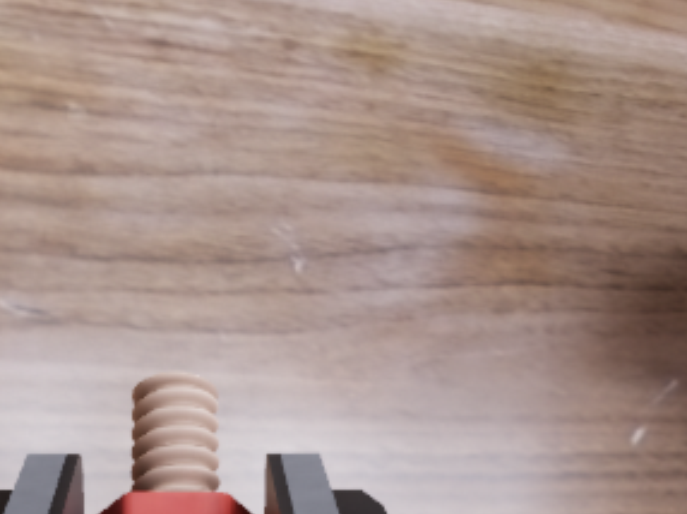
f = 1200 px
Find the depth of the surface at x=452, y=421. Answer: ~28.3 centimeters
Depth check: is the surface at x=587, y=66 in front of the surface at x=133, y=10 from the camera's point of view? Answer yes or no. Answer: no
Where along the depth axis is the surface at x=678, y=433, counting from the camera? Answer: ~30.8 centimeters
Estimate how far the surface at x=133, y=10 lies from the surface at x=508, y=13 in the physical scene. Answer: ~10.6 centimeters
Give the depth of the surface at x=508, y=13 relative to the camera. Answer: ~33.5 centimeters
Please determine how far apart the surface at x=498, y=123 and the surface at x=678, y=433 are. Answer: ~9.0 centimeters
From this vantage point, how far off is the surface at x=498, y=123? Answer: ~32.0 centimeters
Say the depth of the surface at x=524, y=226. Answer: ~31.2 centimeters
